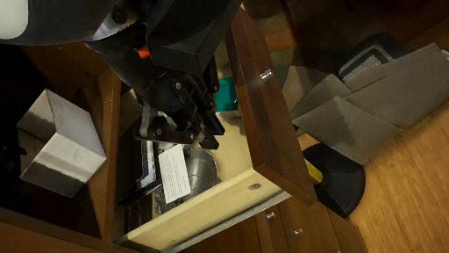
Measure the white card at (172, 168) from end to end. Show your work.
Physical size ≈ 8.3 cm
Endpoints: (169, 149), (178, 197)
Apparent size = √((178 − 169)² + (197 − 149)²) = 49 px
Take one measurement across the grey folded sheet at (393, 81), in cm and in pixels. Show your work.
Physical size ≈ 58.8 cm
Endpoints: (314, 138), (440, 49)
Apparent size = √((440 − 314)² + (138 − 49)²) = 154 px
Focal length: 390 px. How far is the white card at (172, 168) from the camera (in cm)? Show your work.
Distance from the camera = focal length × physical size / apparent size = 390 × 8.3 / 49 = 66.1 cm
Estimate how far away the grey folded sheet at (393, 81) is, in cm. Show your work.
Distance from the camera = focal length × physical size / apparent size = 390 × 58.8 / 154 = 148.9 cm
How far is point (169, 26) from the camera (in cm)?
25.5
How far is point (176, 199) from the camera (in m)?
0.612
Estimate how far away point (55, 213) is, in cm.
59.0
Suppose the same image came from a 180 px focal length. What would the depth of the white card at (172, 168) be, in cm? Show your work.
Distance from the camera = focal length × physical size / apparent size = 180 × 8.3 / 49 = 30.5 cm
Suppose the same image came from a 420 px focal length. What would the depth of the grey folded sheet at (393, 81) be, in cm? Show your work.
Distance from the camera = focal length × physical size / apparent size = 420 × 58.8 / 154 = 160.4 cm
